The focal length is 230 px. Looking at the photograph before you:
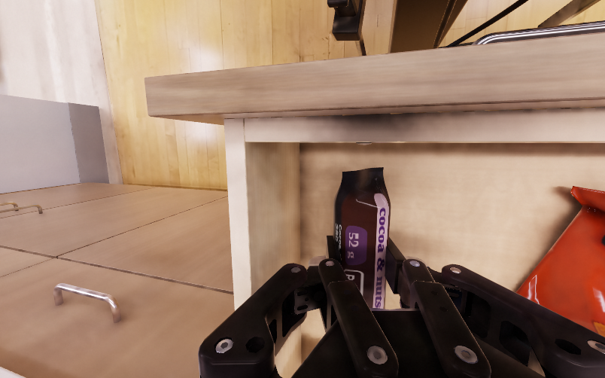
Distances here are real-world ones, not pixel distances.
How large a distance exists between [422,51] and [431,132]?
3.3cm

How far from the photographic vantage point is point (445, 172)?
6.67 inches

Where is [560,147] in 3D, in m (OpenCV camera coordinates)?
(0.178, -0.029, 0.143)

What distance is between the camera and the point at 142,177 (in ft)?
4.100

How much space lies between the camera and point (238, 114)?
0.103m

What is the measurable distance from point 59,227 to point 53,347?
1.569 ft

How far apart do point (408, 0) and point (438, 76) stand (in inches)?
13.21

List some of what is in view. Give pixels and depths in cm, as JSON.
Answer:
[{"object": "cabinet door", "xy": [89, 218], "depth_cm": 65.0}]

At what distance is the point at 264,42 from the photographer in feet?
2.941

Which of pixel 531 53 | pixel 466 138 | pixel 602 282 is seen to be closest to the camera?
pixel 531 53

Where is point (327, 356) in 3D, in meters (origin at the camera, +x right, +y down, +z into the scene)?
(0.009, 0.052, 0.073)

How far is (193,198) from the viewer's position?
86.3 centimetres

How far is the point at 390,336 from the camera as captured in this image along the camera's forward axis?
0.260 ft

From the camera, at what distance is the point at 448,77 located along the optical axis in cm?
7.2

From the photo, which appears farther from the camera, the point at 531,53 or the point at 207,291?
the point at 207,291

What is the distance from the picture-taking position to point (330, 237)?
16.0cm

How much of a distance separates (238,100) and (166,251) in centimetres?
44.5

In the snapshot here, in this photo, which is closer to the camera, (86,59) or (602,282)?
(602,282)
